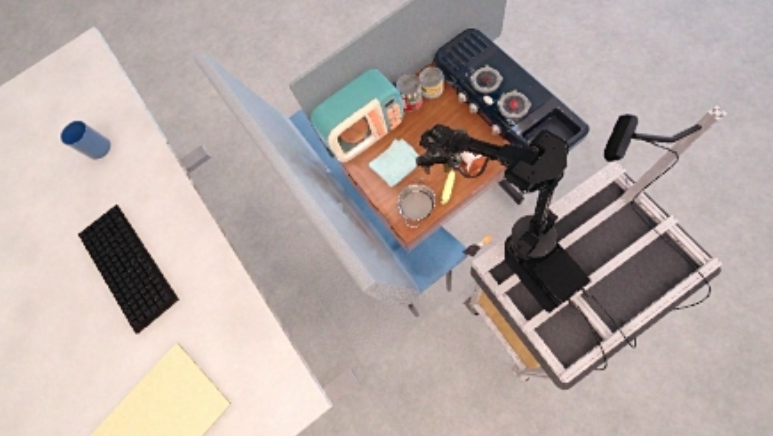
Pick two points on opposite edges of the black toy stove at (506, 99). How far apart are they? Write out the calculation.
Physical size ~ 18.4 cm
Opposite edges: (487, 122), (529, 73)
Apparent size = sqrt((529 - 487)**2 + (122 - 73)**2) = 65 px
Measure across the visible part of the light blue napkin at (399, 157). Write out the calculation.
Physical size ~ 12.4 cm
Opposite edges: (380, 176), (411, 146)
Apparent size = sqrt((411 - 380)**2 + (176 - 146)**2) = 43 px
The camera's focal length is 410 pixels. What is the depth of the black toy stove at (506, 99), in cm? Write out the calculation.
Depth = focal length * physical size / apparent size = 410 * 18.4 / 65 = 116.1 cm
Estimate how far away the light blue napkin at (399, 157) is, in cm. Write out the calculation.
Depth = focal length * physical size / apparent size = 410 * 12.4 / 43 = 118.2 cm
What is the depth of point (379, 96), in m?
1.045
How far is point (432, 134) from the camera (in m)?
0.873
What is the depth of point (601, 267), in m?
0.990
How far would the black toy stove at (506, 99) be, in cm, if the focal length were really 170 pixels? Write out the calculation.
Depth = focal length * physical size / apparent size = 170 * 18.4 / 65 = 48.1 cm
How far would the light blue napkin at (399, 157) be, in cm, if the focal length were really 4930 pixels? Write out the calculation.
Depth = focal length * physical size / apparent size = 4930 * 12.4 / 43 = 1421.7 cm
